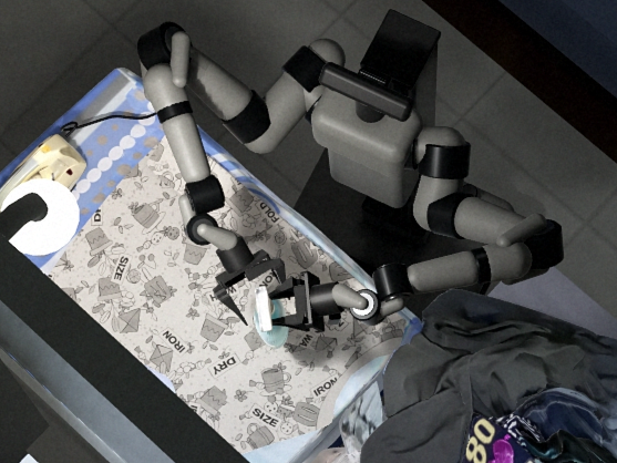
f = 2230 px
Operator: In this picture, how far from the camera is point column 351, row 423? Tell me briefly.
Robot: Maybe 4.26 meters.
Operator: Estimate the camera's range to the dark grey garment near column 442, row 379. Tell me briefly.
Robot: Somewhere near 4.25 meters.
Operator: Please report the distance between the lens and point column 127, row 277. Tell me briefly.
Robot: Approximately 4.30 meters.
